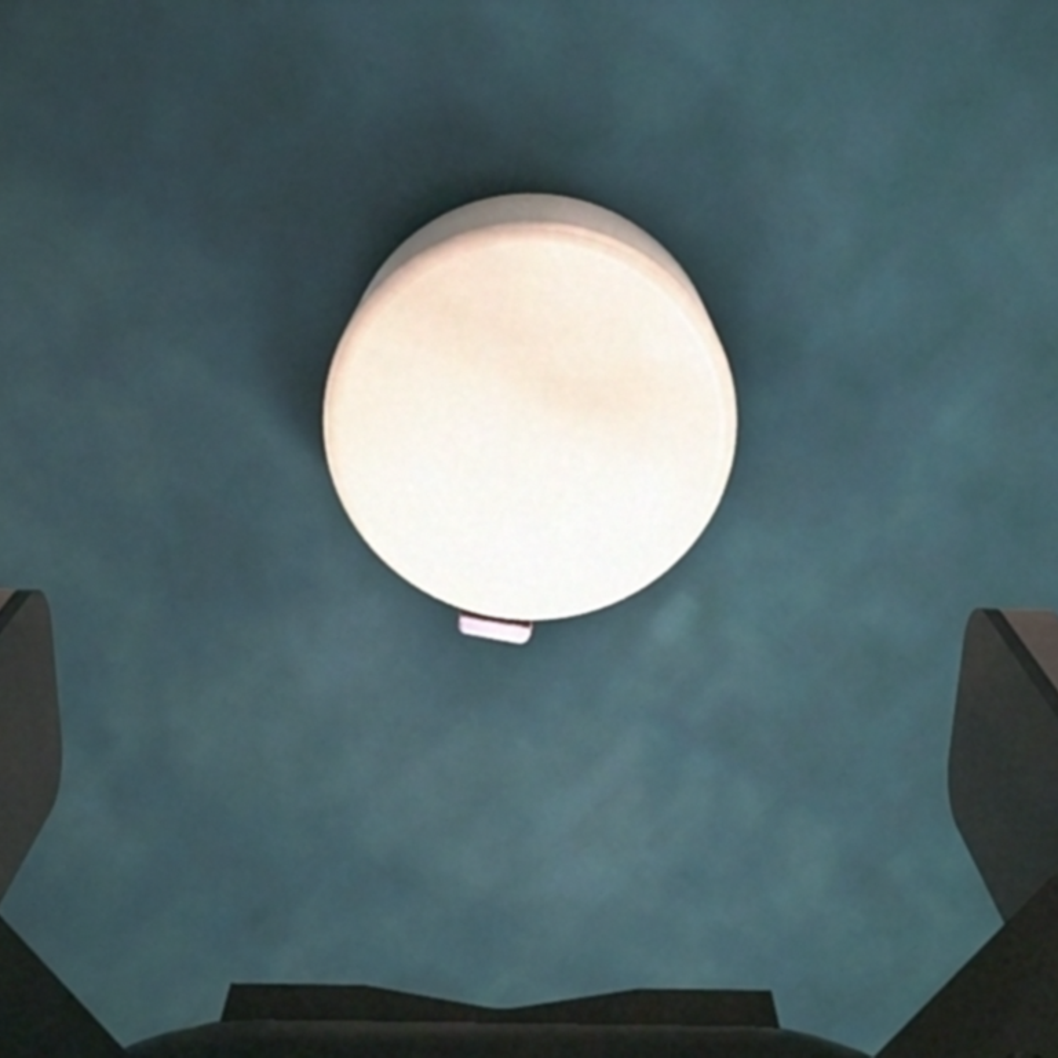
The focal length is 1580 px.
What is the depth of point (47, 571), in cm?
24.1
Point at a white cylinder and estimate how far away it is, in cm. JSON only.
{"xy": [543, 471], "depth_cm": 20.8}
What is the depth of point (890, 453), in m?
0.235
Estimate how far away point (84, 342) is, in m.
0.229
